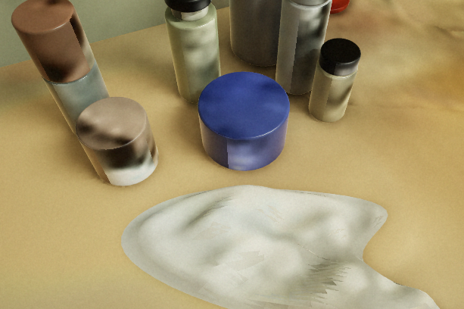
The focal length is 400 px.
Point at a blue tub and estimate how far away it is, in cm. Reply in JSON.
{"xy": [236, 138], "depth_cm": 40.4}
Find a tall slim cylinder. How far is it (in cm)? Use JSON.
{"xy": [60, 71], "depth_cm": 38.4}
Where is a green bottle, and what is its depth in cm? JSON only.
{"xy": [190, 23], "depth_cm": 41.6}
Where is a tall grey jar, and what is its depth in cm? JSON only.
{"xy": [316, 2], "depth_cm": 40.9}
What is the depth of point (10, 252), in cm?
39.9
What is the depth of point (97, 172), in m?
0.438
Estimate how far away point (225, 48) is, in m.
0.565
